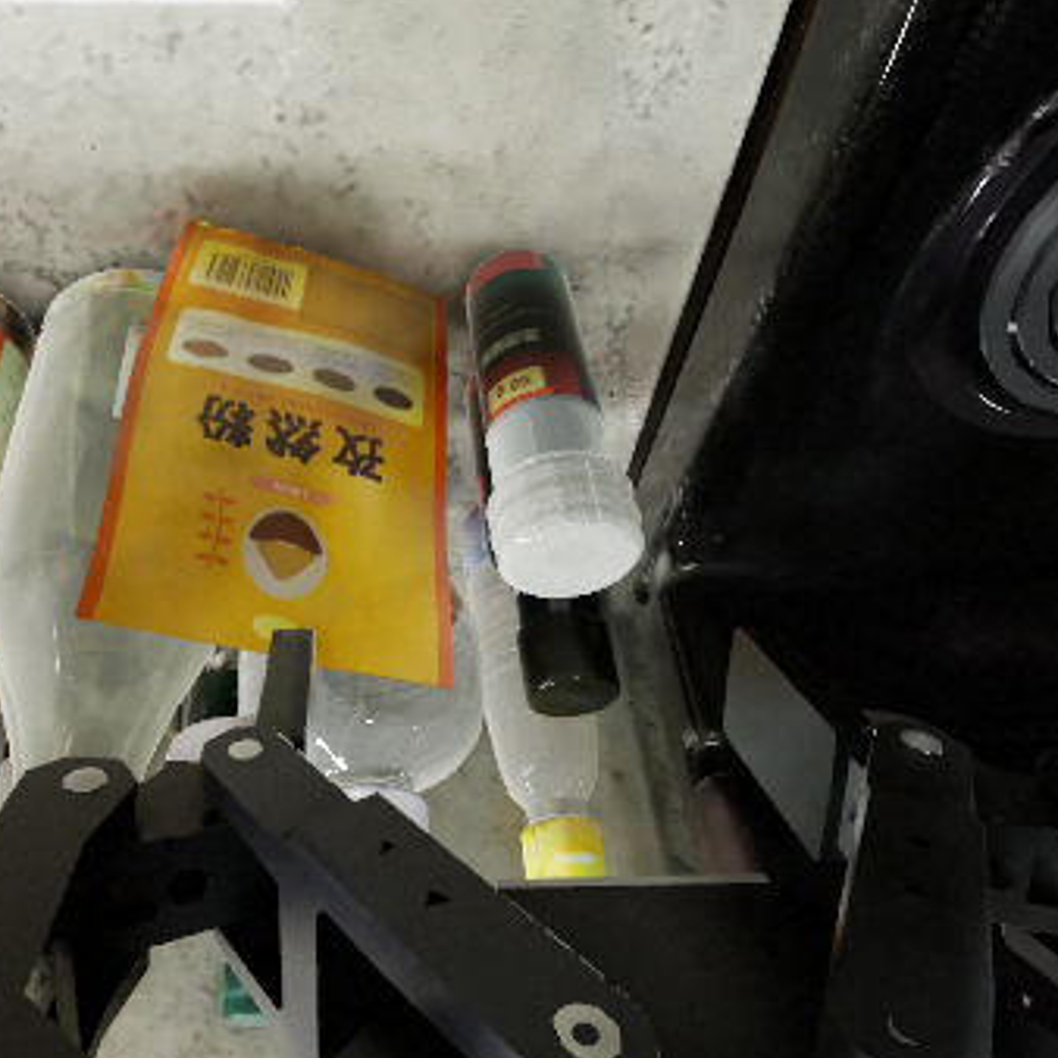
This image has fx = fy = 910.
Q: teleop here, will the small spice jar at pixel (552, 399) fit between the pads at 9.1 centimeters open? True or false?
A: true
Q: The small spice jar at pixel (552, 399) is how far from the camera?
A: about 31 centimeters
Q: Give the 3D distance separating the yellow food packet at pixel (295, 455) and the small spice jar at pixel (552, 399).
A: about 9 centimeters
